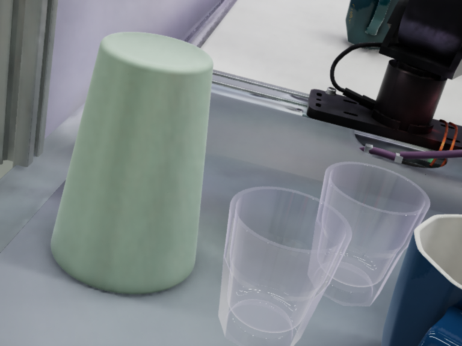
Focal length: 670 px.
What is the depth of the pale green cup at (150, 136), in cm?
37.1
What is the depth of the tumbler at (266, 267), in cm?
34.4
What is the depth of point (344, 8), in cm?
129.8
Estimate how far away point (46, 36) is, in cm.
45.4
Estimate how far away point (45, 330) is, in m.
0.336
